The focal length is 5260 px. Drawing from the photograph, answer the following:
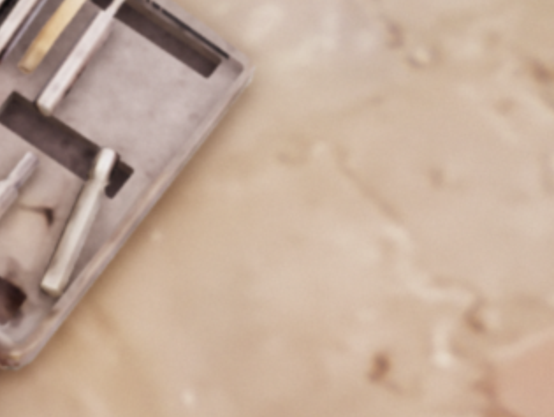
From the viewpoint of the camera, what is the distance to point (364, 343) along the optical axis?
2387 millimetres

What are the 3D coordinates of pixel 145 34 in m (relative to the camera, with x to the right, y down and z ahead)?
(-0.061, -0.080, 2.429)

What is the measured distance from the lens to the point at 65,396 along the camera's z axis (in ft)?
7.766

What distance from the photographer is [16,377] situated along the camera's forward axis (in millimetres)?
2369

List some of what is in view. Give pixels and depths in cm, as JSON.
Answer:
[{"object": "thin yellowish rod", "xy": [46, 34], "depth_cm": 240.6}]

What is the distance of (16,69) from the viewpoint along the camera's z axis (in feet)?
7.896

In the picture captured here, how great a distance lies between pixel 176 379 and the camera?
2374mm

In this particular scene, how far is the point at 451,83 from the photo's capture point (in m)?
2.436

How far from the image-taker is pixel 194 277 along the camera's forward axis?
94.18 inches

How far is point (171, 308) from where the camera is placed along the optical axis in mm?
2386
